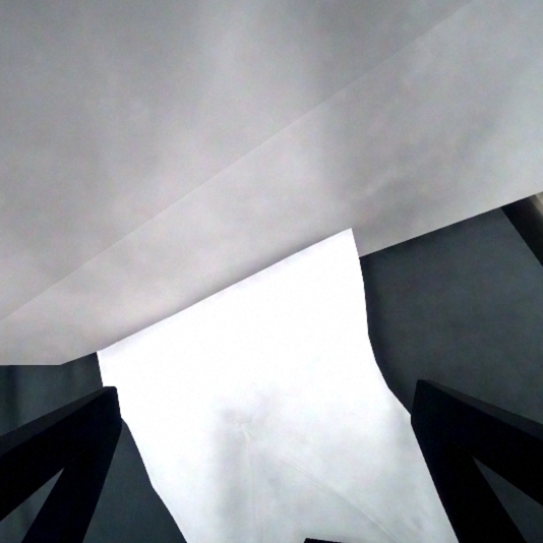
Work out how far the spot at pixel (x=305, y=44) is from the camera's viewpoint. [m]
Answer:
Around 0.054 m.
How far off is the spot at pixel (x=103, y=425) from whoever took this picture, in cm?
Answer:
Somewhere near 7.3 cm.
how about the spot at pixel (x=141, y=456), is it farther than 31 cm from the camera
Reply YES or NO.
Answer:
NO.
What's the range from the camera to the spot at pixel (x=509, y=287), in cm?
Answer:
About 13.0 cm.
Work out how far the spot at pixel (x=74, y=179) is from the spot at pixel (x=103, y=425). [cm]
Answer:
Around 5.8 cm.
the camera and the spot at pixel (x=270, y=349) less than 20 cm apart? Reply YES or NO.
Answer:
YES.
